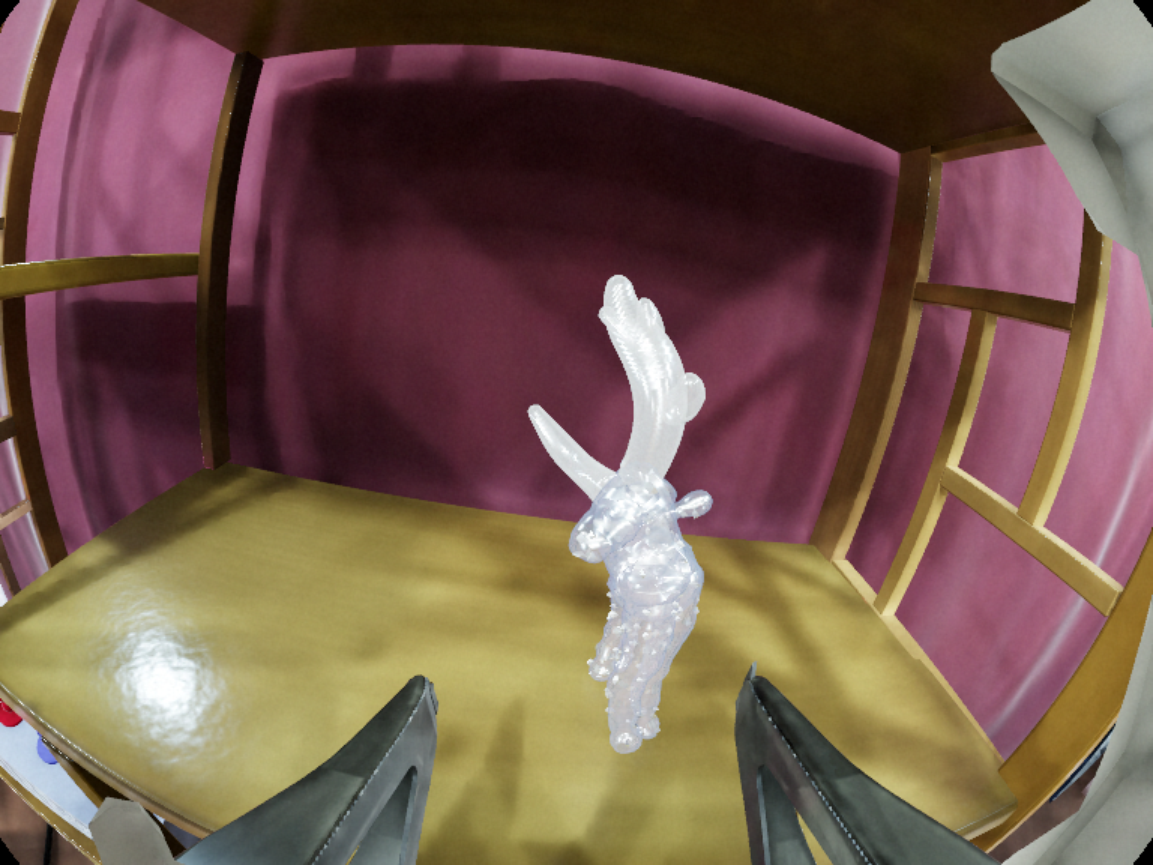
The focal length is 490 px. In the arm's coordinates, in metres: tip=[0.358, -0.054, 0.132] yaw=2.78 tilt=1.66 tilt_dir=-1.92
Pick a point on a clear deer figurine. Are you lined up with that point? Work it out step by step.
Clear deer figurine: pixel (667, 593)
Where the gripper would land if lowered straight down: (551, 822)
Offset right in the image ≈ 0.018 m
Offset up in the image ≈ 0.027 m
Image right, in the arm's axes = (cos(yaw), sin(yaw)) = (cos(2.78), sin(2.78)) = (-0.935, 0.354)
Image up, in the arm's axes = (-sin(yaw), cos(yaw)) = (-0.354, -0.935)
Move = offset right · image right + offset up · image up = 0.018 · (-0.935, 0.354) + 0.027 · (-0.354, -0.935) = (-0.026, -0.019) m
Target = tip + move = (0.358, -0.054) + (-0.026, -0.019) = (0.332, -0.073) m
Distance to move = √((-0.026)² + (-0.019)²) = 0.032 m
Lined up (within 0.02 m)? 0.032 ≥ 0.02, so no
